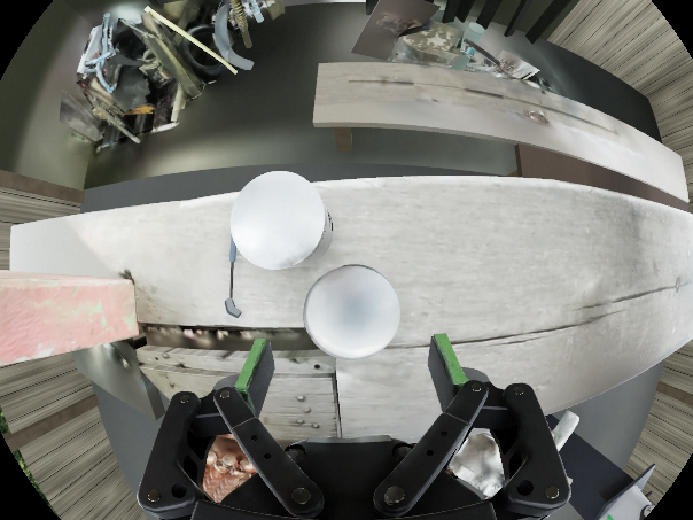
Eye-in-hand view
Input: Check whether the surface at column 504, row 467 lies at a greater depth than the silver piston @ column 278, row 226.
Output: Nope.
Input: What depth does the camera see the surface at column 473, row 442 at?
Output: Approx. 42.1 cm.
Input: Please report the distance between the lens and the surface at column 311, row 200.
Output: Approx. 17.7 cm.
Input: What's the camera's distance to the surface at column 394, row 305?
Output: Approx. 18.1 cm.
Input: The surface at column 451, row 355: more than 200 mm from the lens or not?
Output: Nope.
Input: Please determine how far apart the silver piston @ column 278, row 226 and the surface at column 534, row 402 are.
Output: Approx. 17.1 cm.
